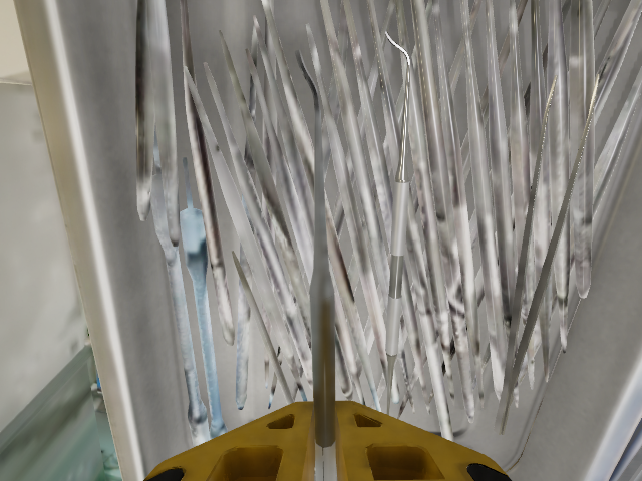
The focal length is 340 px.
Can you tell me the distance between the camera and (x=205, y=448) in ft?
0.21

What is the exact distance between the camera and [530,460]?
17.9 cm

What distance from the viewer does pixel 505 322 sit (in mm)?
145

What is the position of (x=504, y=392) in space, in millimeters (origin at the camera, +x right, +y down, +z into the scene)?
(80, 67, 151)

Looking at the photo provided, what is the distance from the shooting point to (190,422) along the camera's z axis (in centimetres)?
16.7

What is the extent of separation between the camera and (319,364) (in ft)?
0.24

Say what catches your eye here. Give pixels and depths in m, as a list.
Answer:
- metal tweezers (541, 289): 0.131 m
- pale blue instrument (173, 260): 0.137 m
- thin steel instrument (228, 185): 0.123 m
- metal instrument (200, 171): 0.126 m

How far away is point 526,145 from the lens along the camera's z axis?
11.7cm

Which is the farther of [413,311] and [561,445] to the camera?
[561,445]

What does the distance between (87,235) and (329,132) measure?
0.09m

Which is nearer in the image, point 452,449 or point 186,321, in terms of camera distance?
point 452,449

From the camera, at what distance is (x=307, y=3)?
0.364 feet

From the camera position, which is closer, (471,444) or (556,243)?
(556,243)

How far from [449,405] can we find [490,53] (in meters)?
0.15

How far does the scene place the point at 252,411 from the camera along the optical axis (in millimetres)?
174

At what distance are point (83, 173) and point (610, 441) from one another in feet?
0.73

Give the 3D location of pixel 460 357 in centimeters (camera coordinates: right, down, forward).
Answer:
(6.1, 5.1, 14.9)

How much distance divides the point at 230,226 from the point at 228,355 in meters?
0.06
